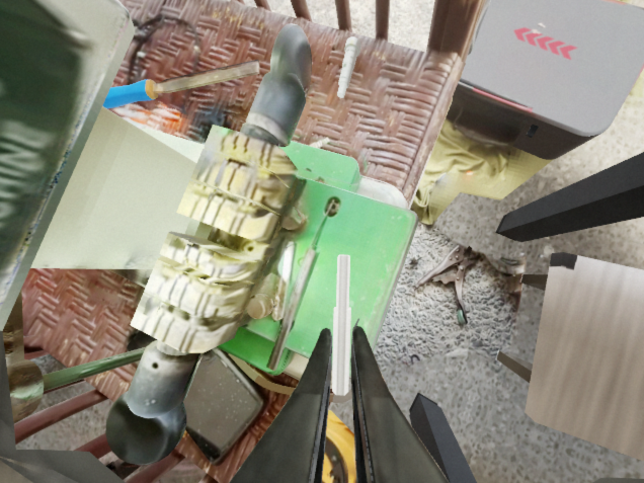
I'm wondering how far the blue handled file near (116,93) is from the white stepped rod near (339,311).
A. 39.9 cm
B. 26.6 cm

A

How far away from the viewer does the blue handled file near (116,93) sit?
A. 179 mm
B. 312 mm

B

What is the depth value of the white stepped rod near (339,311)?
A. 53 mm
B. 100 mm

B

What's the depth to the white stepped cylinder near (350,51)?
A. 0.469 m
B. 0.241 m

B

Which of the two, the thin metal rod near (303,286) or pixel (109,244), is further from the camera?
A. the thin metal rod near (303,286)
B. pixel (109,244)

B

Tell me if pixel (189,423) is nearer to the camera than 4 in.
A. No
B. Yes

A

